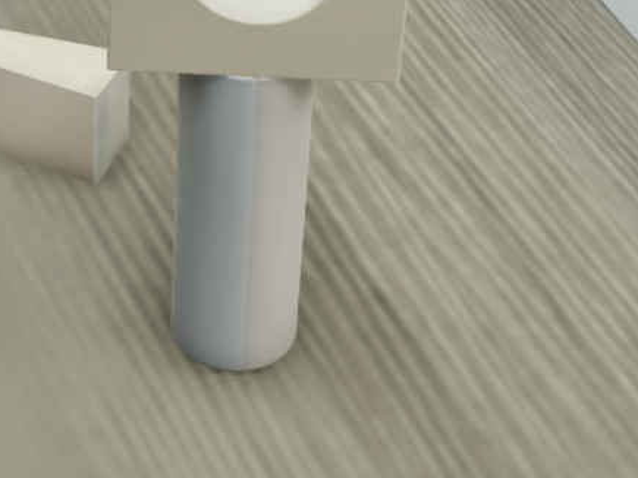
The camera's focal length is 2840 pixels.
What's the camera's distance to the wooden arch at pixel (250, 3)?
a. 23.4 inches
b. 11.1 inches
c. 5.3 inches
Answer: a. 23.4 inches
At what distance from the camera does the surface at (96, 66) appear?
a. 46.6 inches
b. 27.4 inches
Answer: b. 27.4 inches
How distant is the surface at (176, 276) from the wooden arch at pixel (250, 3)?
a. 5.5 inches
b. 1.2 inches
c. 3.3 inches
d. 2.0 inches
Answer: c. 3.3 inches
